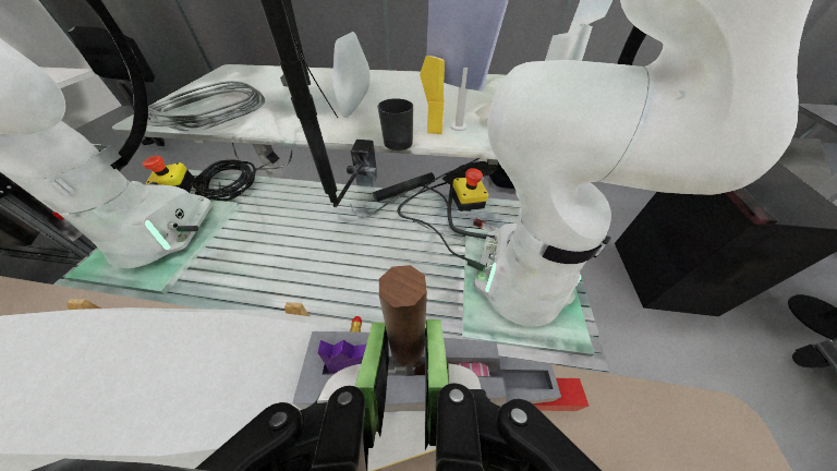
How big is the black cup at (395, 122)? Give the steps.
Physical size ≈ 13.5 cm
Edge pixels: (395, 98), (395, 150)
Size in pixels = 150 - 98 = 52 px
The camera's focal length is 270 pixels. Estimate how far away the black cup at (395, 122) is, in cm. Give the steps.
Depth = focal length * physical size / size in pixels = 270 * 13.5 / 52 = 70.1 cm
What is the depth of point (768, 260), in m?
1.01
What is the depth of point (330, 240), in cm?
65.7
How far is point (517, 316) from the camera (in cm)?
48.5
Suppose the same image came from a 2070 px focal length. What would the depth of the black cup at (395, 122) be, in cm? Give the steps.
Depth = focal length * physical size / size in pixels = 2070 * 13.5 / 52 = 537.4 cm
